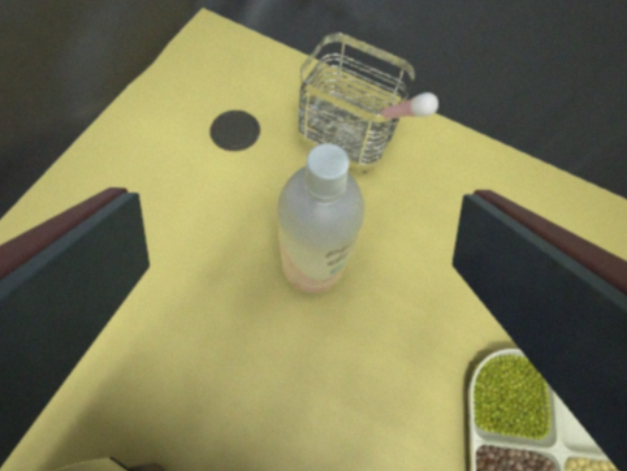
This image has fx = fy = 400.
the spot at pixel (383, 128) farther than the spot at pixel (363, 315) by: 2.8 inches
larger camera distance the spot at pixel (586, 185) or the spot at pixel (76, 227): the spot at pixel (586, 185)
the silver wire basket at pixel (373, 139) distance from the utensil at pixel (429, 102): 6.2 inches
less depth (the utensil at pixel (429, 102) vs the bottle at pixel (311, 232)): the bottle
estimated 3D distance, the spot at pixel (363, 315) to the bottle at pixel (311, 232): 6.4 inches
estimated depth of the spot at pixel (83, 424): 13.9 inches
